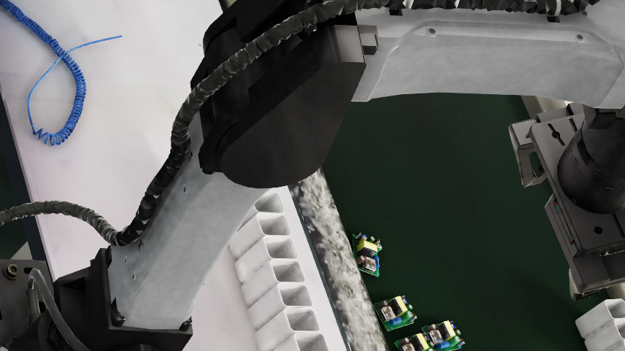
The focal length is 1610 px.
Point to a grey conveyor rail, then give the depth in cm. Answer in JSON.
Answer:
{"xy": [359, 345], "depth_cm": 154.2}

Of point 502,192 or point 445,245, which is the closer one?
point 445,245

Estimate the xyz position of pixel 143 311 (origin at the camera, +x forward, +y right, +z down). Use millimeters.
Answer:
(1096, -115, 93)

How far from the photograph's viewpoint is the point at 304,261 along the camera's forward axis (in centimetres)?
155.9

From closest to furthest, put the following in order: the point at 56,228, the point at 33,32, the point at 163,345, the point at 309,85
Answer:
the point at 309,85
the point at 163,345
the point at 56,228
the point at 33,32

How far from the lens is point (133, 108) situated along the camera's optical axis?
5.023 feet

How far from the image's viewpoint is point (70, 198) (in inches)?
55.92

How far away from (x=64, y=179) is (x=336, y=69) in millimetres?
603

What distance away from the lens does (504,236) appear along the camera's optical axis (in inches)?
71.32

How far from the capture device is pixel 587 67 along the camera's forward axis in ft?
3.082

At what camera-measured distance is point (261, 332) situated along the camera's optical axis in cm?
145.7

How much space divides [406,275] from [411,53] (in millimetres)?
790

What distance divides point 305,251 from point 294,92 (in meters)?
0.692

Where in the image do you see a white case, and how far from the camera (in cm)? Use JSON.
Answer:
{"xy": [309, 349], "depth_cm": 145.9}

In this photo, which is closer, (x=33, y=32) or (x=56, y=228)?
(x=56, y=228)

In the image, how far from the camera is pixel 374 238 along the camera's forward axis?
165.0 centimetres

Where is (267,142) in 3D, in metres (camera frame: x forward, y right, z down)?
(0.923, -0.026, -0.019)

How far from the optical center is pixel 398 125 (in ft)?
5.917

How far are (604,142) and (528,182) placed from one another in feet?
0.585
